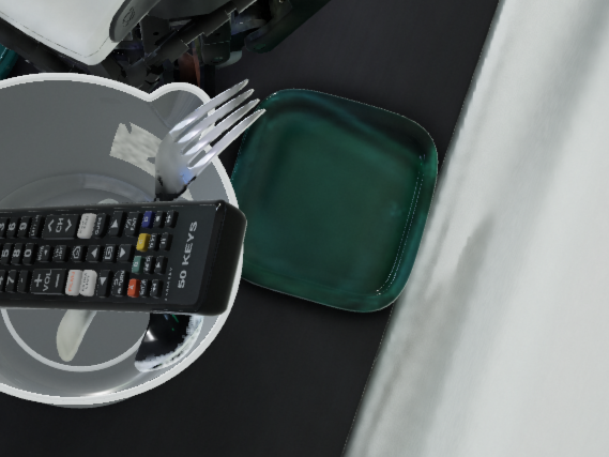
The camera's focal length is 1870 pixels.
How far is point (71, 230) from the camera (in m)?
0.752
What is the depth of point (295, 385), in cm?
81.1
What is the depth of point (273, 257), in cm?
82.2
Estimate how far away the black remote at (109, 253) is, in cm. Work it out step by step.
Actual span ≈ 4.4 cm
Edges: (107, 311), (111, 203)
Span in pixels = sqrt((111 - 107)^2 + (311 - 203)^2) = 108 px
Depth = focal length * actual span / span in pixels = 1870 * 4.4 / 108 = 76.2 cm
